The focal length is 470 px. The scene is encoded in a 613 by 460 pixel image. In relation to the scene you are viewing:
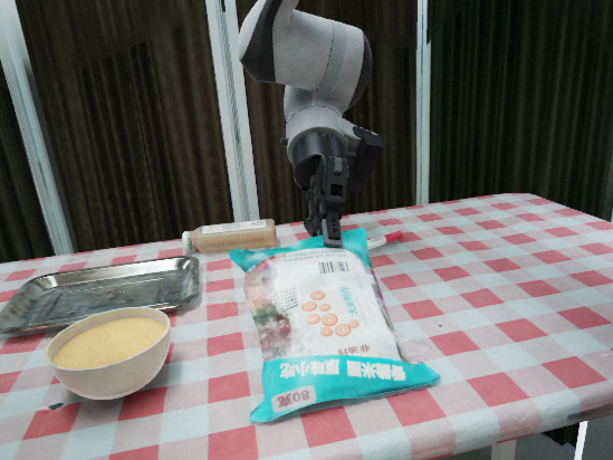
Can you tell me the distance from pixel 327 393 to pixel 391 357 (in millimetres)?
71

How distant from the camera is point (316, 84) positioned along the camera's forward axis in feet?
2.130

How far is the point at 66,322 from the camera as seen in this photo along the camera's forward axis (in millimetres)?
588

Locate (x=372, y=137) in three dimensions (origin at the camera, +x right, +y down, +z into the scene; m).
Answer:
(0.090, -0.126, 0.647)

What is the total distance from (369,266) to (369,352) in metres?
0.141

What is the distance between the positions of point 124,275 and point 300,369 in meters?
0.427

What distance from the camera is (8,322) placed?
61.2 centimetres

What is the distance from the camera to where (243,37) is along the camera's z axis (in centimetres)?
61.7

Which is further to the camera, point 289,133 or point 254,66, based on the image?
point 289,133

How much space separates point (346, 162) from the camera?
57.1 centimetres

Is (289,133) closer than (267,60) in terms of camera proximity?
No

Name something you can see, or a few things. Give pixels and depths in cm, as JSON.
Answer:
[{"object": "silver metal tray", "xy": [54, 305], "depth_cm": 66.6}, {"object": "bowl", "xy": [133, 372], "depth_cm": 43.6}, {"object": "brown bottle", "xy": [211, 236], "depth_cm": 80.3}]

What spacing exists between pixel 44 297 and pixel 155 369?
0.334m

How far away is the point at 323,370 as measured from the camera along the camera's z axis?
42.7 centimetres

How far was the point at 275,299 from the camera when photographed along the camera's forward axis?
50.6 cm

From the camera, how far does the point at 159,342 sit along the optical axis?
1.487 feet

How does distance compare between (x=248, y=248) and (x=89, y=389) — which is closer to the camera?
(x=89, y=389)

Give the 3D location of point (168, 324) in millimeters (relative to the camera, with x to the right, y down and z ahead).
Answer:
(-141, 96, 482)
